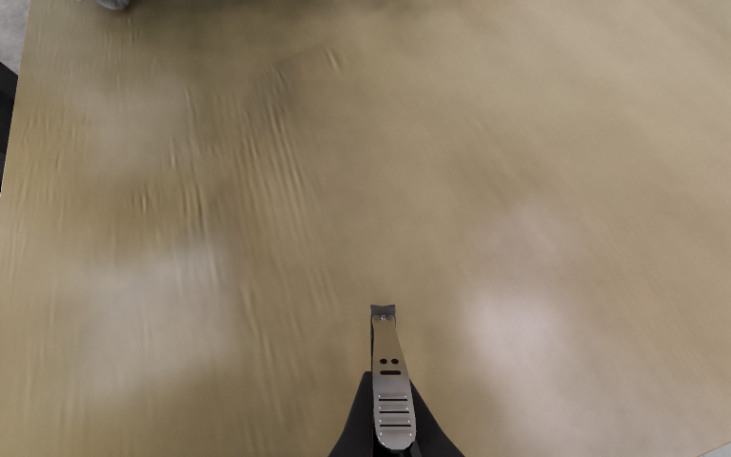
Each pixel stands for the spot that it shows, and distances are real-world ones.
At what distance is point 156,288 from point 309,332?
0.315ft

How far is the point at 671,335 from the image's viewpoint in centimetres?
16.0

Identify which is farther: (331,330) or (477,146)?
(477,146)

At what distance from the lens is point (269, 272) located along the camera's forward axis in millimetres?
175

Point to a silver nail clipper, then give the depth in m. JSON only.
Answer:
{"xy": [388, 356], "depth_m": 0.089}

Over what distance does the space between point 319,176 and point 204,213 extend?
0.259 ft

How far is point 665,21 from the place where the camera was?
262 mm

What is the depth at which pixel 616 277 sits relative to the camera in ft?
0.567

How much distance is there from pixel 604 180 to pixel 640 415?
0.140m

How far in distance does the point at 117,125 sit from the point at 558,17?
0.384m

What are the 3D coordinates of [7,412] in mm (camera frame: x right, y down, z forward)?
(-182, 94, 147)

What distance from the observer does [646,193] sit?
194mm

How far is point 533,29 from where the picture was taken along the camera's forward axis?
0.849 ft

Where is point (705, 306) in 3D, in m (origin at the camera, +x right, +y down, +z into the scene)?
(0.195, 0.044, 0.166)

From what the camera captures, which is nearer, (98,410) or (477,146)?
(98,410)

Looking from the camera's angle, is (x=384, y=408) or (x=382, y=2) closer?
(x=384, y=408)

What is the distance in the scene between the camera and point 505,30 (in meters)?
0.258

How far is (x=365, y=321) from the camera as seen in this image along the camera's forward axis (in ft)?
0.537
